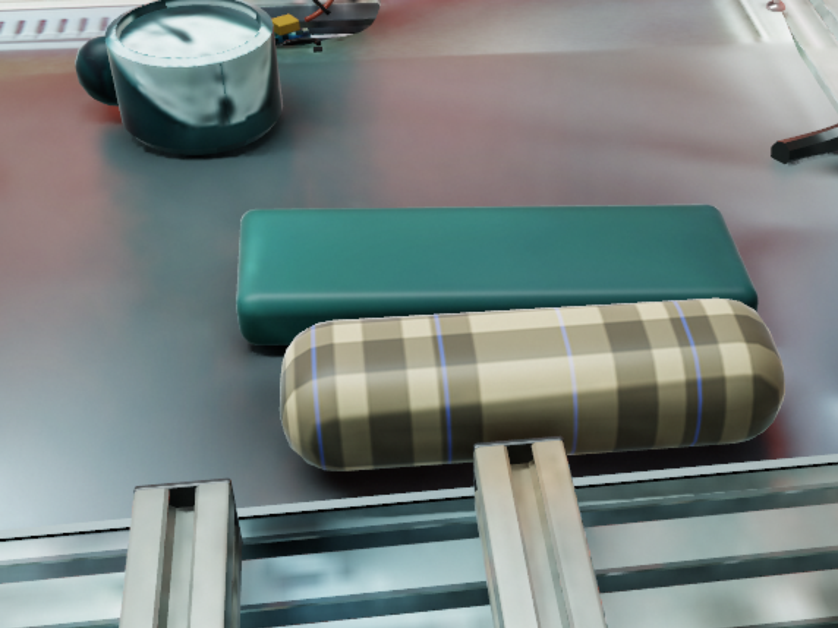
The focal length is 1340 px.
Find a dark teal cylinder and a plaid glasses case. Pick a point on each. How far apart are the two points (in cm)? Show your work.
Dark teal cylinder: pixel (199, 84), depth: about 59.9 cm
Plaid glasses case: pixel (424, 404), depth: about 44.2 cm
Gap across the image: about 18.6 cm
Depth gap = 59.9 - 44.2 = 15.7 cm
Straight-line distance = sqrt(gap across the image^2 + depth gap^2) = sqrt(18.6^2 + 15.7^2) = 24.3 cm
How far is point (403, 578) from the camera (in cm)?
43.6
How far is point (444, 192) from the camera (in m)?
0.61
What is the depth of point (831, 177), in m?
0.63
